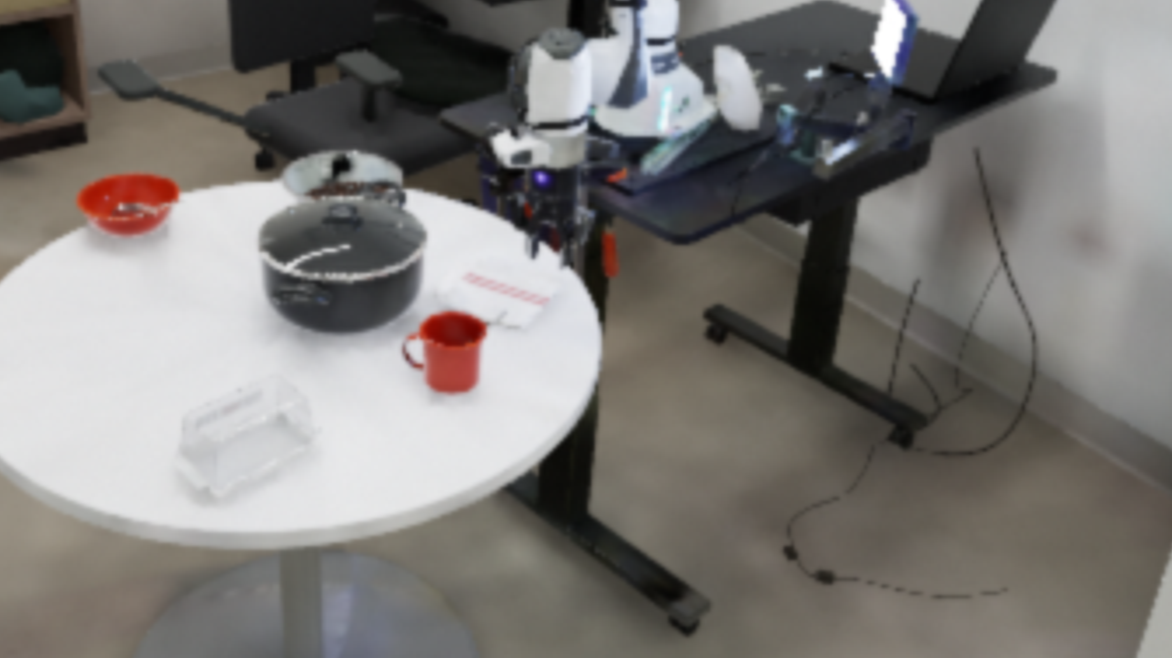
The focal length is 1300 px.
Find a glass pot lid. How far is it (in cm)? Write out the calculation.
Position in the image: (376, 243)
Opposite edges: (258, 238), (425, 238)
Span in the image = 425 - 258 = 167 px
Physical span ≈ 24.2 cm
Distance from the camera = focal length * physical span / span in the image = 1300 * 24.2 / 167 = 188.4 cm
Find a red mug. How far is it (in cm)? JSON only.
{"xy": [449, 369], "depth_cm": 174.0}
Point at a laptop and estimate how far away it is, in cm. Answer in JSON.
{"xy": [1012, 15], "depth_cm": 250.6}
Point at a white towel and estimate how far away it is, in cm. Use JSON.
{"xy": [474, 288], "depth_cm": 199.2}
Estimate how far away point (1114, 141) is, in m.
2.695
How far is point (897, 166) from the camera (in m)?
2.546
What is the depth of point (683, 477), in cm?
275.5
